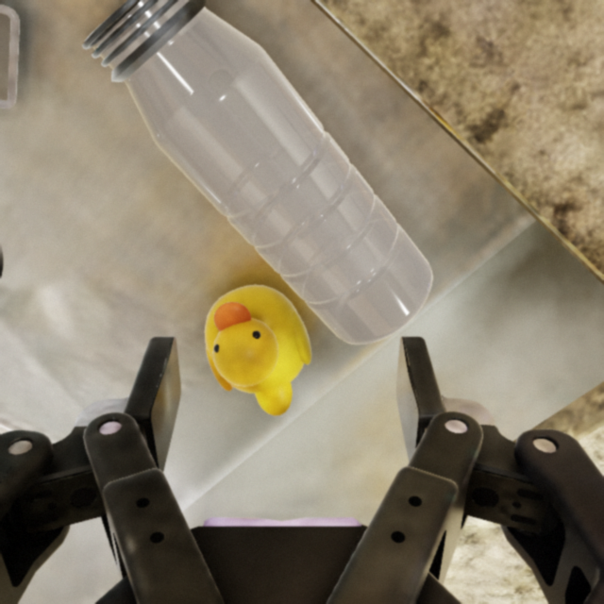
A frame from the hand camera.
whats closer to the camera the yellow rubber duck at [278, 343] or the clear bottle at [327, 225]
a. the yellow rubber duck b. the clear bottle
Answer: b
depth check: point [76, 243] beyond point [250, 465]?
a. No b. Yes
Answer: a
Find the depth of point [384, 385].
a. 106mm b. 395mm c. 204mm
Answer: b
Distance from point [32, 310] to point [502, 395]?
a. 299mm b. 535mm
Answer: a
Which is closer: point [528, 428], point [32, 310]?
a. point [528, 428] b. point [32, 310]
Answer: a
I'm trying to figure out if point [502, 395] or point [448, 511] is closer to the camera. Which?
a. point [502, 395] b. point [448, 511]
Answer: b
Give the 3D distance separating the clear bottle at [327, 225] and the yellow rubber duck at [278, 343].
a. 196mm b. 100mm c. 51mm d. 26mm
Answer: b
